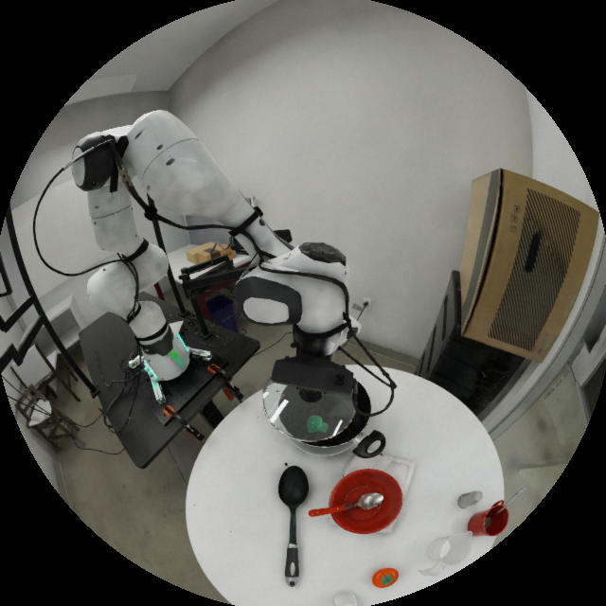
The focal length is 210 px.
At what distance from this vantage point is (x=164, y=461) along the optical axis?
931 mm

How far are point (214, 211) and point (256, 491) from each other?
2.080 ft

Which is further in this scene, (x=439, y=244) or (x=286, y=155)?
(x=286, y=155)

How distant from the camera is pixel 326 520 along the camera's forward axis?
313 mm

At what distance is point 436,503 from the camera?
0.288m

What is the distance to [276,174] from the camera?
4.865ft

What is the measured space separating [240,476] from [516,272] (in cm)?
89.9

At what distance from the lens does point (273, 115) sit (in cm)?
119.7

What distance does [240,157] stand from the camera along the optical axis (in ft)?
5.176

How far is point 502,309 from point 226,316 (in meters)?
1.928

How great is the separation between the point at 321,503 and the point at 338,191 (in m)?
1.551

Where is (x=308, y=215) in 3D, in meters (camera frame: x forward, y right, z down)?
(1.514, 0.039, -0.657)

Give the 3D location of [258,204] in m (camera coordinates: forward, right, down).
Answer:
(1.745, -0.402, -0.875)

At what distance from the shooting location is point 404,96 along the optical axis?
0.699 metres

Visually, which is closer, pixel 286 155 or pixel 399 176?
pixel 399 176

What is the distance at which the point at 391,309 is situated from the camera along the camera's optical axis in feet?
4.828

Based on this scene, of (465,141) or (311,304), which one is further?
(465,141)

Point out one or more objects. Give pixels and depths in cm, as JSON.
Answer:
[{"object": "brown box", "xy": [508, 300], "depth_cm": 39.0}, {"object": "black pot", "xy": [360, 436], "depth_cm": 42.6}, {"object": "red bowl", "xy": [362, 478], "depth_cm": 37.1}, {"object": "black serving spoon", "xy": [292, 497], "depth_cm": 36.9}]
